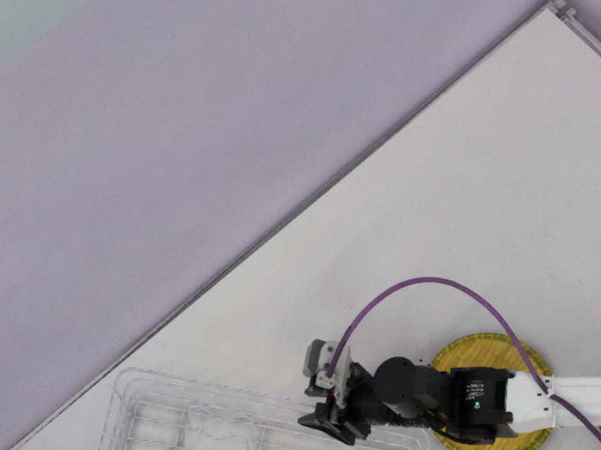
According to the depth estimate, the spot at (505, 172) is 7 ft from the camera.
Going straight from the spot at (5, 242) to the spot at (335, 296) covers 2 ft.
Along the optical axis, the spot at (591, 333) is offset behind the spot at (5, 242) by 2 ft.
